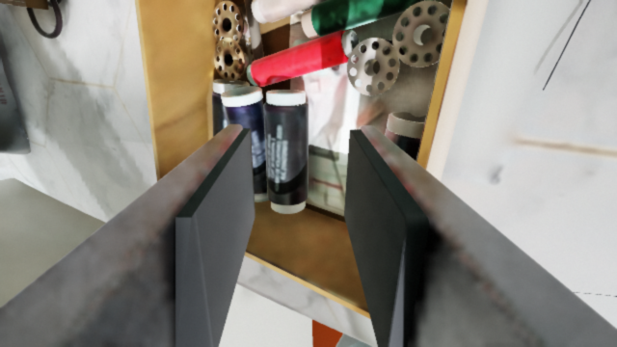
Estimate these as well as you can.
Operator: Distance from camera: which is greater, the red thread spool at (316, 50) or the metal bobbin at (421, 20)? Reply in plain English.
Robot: The farther one is the red thread spool.
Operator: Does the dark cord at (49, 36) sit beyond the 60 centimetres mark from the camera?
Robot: No
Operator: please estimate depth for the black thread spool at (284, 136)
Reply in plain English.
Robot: Maybe 13.8 centimetres.
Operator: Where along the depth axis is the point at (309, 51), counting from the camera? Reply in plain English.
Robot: 12.7 centimetres, roughly.
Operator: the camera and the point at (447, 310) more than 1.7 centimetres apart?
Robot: Yes
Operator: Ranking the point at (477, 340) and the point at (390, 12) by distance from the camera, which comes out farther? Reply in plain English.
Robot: I'd go with the point at (390, 12).
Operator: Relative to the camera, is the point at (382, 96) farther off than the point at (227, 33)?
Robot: No
